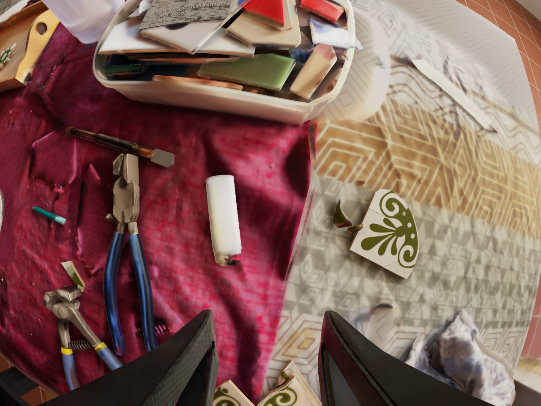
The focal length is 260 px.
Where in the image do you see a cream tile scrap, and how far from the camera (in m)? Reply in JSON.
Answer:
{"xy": [247, 28], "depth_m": 0.185}

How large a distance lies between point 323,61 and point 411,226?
170mm

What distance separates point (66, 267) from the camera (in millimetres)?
217

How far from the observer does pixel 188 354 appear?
5.7cm

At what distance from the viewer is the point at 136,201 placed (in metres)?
0.218

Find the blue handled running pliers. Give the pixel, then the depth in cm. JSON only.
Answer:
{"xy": [124, 169], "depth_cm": 20.9}

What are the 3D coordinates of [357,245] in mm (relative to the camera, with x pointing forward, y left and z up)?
(224, -78, -38)

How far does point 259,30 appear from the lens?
18.5 centimetres

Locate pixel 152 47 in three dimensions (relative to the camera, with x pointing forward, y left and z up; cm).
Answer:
(18.2, 10.2, 13.4)

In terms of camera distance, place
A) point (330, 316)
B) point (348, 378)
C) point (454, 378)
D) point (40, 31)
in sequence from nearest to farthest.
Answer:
point (348, 378) → point (330, 316) → point (454, 378) → point (40, 31)

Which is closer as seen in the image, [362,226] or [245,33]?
[245,33]

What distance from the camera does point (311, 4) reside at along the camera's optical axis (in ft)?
0.678

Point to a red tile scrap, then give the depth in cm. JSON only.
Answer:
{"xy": [334, 11], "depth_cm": 20.7}

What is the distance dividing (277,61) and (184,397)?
8.54 inches

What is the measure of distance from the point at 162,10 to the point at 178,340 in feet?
0.844

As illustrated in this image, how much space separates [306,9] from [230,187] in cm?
19.5

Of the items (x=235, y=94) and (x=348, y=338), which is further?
(x=235, y=94)

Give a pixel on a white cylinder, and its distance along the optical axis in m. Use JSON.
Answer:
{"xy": [225, 218], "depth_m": 0.218}

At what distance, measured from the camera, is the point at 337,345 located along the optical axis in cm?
6.6

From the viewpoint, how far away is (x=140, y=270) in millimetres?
208

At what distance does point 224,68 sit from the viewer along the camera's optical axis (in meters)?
0.189
